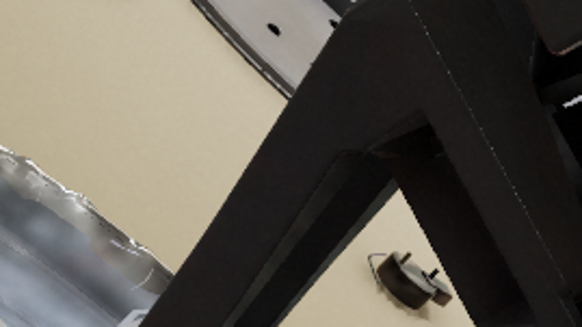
1. distance from camera to the small dark cylinder @ [425, 286] in metres? Use a full sentence.
The small dark cylinder @ [425, 286] lies at roughly 0.680 m from the camera.
2. How much farther into the scene does point [252, 33] lie than point [55, 53] in metres? Use a full sentence.
Point [252, 33] is more remote from the camera than point [55, 53] by 0.193 m.
3. Which sits closer to the camera, point [85, 306] or point [570, 211], in this frame? Use a full sentence.
Of point [85, 306] and point [570, 211], the lower depth value goes to point [570, 211].
4. Estimate how far from the lens point [91, 63] is. In metres, please. Use a full sentence.
Point [91, 63] lies at roughly 0.634 m from the camera.
5. Tell me the distance between the camera and point [154, 211]. In metres, please. Use a full sentence.
In this image, the depth of point [154, 211] is roughly 0.572 m.
